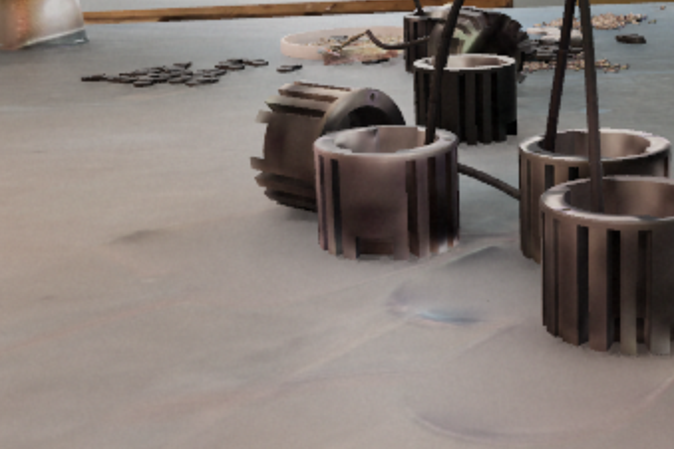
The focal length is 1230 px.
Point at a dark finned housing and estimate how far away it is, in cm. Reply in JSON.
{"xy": [398, 197], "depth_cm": 41.1}
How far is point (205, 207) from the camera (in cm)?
49.6
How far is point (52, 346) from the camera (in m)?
0.352
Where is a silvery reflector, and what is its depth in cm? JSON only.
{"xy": [32, 0], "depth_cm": 99.9}
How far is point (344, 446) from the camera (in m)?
0.283
